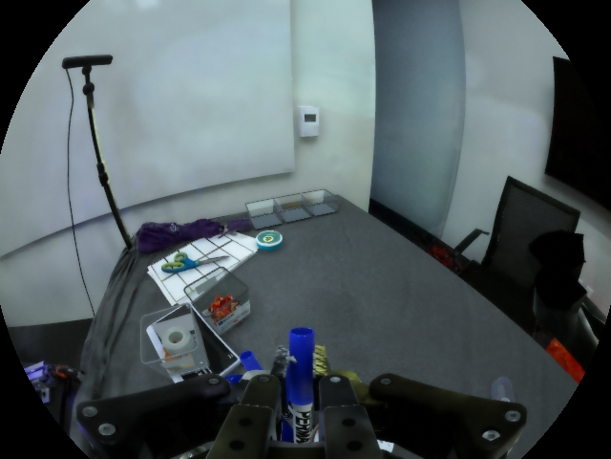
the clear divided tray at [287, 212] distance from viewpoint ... 71.5 cm.
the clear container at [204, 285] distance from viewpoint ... 39.8 cm.
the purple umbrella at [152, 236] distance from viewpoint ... 55.5 cm.
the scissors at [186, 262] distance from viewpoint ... 52.9 cm.
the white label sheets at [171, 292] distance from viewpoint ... 44.3 cm.
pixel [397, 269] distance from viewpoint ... 51.7 cm.
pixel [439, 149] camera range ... 151.4 cm.
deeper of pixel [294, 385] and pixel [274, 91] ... Pixel [274, 91].
